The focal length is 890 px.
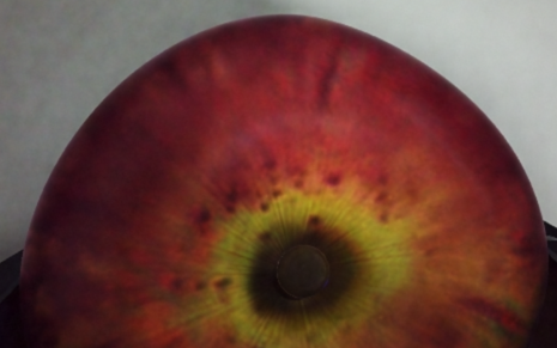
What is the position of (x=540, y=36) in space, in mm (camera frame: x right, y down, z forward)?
(56, -29, 188)

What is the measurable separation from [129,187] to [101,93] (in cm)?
9.1

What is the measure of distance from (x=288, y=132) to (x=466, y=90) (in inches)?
3.69

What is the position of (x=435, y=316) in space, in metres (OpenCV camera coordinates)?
(0.018, 0.016, 0.101)

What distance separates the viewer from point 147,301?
99mm

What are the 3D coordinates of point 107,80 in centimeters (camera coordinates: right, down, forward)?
(-3.6, -2.0, 18.8)

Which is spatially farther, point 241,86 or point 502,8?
point 502,8

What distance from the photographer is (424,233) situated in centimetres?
10.3

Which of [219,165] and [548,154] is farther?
[548,154]

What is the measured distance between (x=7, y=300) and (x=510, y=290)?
0.198 feet

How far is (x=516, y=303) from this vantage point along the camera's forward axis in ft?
0.34

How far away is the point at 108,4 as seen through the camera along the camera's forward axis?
7.48 inches

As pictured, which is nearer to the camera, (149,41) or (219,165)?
(219,165)

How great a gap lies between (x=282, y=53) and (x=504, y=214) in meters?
0.03

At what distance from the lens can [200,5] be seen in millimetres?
190

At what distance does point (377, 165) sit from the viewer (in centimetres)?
10.3

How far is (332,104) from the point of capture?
0.10m

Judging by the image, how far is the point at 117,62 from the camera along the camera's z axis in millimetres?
189

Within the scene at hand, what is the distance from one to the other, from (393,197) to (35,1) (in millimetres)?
114

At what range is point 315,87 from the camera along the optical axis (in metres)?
0.10
